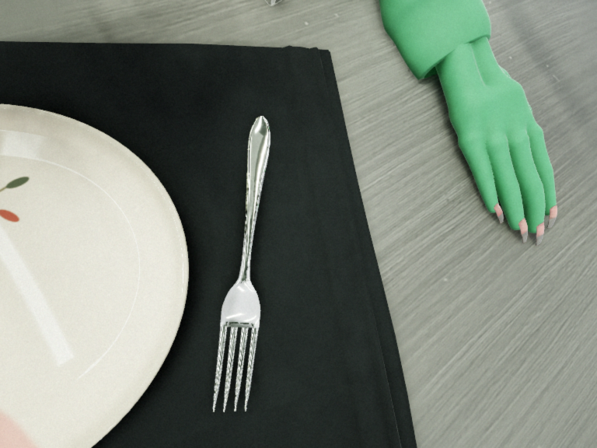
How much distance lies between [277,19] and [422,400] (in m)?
0.345

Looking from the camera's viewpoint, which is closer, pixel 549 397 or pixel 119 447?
pixel 119 447

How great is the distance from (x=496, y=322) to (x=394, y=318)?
0.101 metres

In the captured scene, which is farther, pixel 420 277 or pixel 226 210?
pixel 420 277

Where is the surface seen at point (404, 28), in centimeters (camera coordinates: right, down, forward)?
(10.0, -18.4, 21.4)

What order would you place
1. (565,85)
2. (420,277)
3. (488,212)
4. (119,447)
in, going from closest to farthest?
(119,447), (420,277), (488,212), (565,85)

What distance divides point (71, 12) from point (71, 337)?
0.231 m

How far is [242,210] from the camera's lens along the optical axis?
0.169m

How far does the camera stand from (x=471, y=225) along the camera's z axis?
0.700ft

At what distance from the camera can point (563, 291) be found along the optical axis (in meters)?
0.223

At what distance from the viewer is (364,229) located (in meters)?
0.187

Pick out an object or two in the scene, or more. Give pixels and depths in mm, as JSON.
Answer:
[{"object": "silver fork", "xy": [235, 316], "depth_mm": 154}]

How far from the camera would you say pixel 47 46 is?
16.0 cm

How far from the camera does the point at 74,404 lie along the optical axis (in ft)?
0.413

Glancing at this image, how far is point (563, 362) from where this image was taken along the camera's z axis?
0.690 feet

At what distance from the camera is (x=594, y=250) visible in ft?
0.789

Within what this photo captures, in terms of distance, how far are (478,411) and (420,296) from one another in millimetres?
101

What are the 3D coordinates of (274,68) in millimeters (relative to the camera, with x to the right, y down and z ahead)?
(-21, -132, 193)
